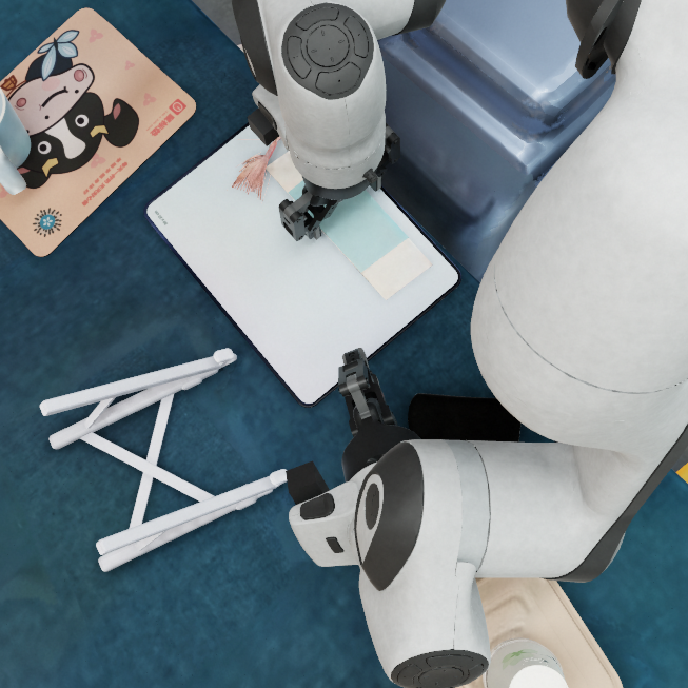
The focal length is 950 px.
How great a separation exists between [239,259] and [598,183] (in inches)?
27.20

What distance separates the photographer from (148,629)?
0.96 m

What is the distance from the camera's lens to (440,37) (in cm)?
108.3

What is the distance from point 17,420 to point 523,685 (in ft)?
1.91

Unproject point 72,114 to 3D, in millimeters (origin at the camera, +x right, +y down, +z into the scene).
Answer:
(-316, -267, 1087)

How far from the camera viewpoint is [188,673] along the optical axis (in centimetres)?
95.4

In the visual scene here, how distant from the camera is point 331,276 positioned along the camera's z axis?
1034mm

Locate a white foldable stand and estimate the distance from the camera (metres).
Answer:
(188,519), 0.899 metres

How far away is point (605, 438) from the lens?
493 mm

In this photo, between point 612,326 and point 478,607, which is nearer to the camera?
point 612,326

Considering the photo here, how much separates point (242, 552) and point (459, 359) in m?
0.30

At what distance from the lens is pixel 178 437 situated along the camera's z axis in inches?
39.59

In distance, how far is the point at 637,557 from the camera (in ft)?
3.17

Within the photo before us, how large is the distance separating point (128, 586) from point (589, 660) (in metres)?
0.46

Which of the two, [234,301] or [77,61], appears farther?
[77,61]

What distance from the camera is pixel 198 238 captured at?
1.05m

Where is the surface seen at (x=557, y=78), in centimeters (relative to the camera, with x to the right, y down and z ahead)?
(23.1, -28.8, 104.8)

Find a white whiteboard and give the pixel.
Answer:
(307, 284)

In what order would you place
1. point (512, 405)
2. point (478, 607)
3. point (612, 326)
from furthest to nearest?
point (478, 607), point (512, 405), point (612, 326)
